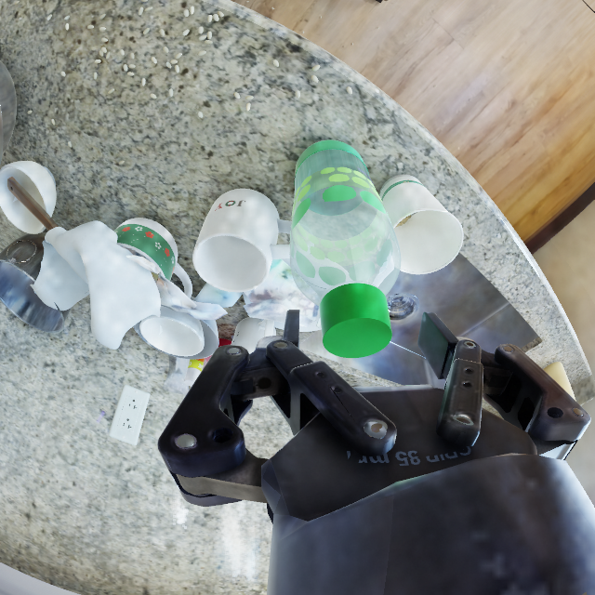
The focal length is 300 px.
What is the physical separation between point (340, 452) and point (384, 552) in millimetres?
42

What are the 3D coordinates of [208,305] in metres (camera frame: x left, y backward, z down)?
(0.132, -0.427, 0.012)

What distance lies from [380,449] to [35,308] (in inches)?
26.49

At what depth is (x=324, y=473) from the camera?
0.063 m

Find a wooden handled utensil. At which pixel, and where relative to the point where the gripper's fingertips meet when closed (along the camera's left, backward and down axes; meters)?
(34, 209), offset (0.420, -0.129, -0.141)

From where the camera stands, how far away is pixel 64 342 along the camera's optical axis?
46.5cm

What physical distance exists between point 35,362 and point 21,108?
1.476ft

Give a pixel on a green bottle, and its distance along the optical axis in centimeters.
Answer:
[338,253], 17.9 centimeters

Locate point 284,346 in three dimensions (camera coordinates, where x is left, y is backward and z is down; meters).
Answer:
(0.005, -0.117, 0.019)

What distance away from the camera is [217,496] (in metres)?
0.071

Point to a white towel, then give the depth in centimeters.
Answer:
[117, 286], 30.9 centimeters

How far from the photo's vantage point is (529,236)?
1340 mm

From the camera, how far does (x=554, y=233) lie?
1.211 metres

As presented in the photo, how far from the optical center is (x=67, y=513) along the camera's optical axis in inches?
11.65

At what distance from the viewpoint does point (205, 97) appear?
0.897 ft

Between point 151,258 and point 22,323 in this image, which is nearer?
point 151,258

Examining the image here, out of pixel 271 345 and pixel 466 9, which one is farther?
pixel 466 9

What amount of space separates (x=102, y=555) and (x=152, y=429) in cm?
27.6

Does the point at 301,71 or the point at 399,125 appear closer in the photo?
the point at 301,71

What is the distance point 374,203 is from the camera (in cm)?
20.5
